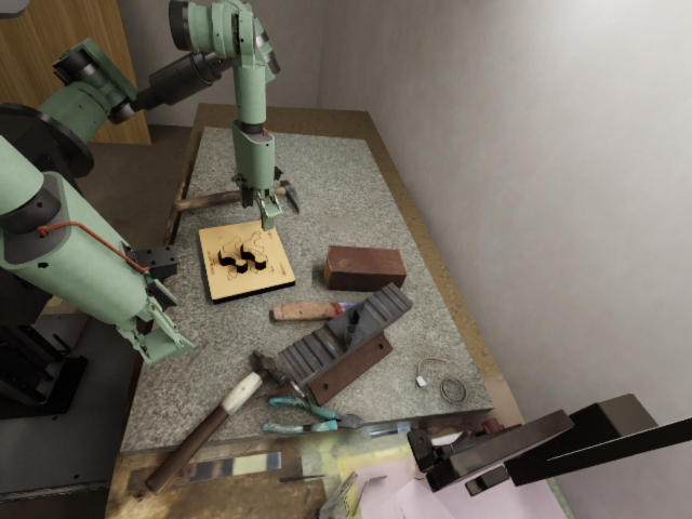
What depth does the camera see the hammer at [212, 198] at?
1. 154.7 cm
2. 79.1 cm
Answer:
2. 79.1 cm
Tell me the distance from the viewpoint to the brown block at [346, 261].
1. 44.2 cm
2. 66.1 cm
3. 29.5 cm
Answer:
2. 66.1 cm
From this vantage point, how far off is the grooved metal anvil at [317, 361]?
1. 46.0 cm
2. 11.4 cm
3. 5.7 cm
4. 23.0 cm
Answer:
1. 46.0 cm
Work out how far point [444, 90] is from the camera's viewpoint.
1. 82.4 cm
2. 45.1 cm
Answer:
1. 82.4 cm
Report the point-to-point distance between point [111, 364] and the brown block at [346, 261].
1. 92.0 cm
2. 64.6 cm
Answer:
1. 92.0 cm
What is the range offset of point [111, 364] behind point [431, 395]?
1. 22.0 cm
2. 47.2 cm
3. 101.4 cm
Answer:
2. 47.2 cm
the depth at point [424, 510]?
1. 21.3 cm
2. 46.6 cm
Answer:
2. 46.6 cm
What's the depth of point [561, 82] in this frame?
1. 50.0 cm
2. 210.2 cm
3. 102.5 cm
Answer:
1. 50.0 cm
